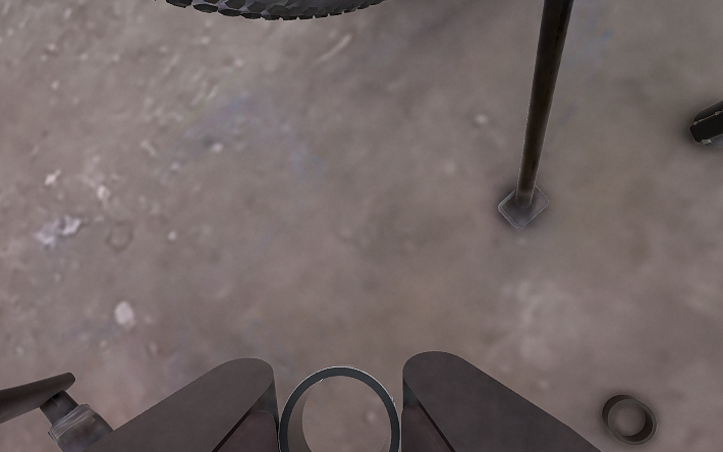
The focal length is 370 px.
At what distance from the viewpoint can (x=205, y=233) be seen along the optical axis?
0.335 m

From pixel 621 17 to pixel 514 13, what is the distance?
0.281ft

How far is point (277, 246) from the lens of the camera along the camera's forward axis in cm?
33.0

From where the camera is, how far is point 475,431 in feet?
0.282

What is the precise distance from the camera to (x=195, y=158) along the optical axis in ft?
1.125

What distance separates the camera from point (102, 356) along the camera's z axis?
1.098 ft

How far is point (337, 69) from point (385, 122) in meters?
0.066

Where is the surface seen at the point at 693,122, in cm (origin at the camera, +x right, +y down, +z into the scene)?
(25.7, -8.0, 28.6)

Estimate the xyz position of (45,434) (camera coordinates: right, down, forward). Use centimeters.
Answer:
(-28.4, 18.7, 33.5)

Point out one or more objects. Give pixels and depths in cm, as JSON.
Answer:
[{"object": "dark ring", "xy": [649, 428], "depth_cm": 28.4}]

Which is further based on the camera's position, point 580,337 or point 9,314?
point 9,314

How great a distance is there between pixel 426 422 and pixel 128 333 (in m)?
0.335

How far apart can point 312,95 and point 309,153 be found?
53 mm

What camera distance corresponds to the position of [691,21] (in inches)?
11.87

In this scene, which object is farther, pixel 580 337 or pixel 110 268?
pixel 110 268

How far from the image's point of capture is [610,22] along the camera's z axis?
1.008ft

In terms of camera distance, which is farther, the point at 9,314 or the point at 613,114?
the point at 9,314

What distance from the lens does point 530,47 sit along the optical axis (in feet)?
1.029
